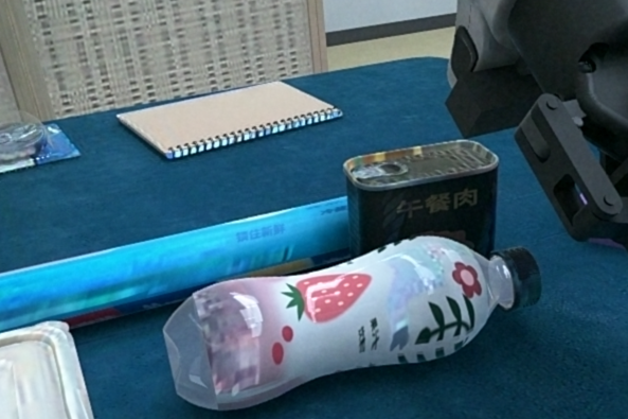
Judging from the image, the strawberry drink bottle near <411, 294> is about 19.8 centimeters long.
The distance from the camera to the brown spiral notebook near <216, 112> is 84.0 centimeters.
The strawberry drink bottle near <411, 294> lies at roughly 39.9 centimeters from the camera.
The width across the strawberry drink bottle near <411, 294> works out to 5.7 centimeters.
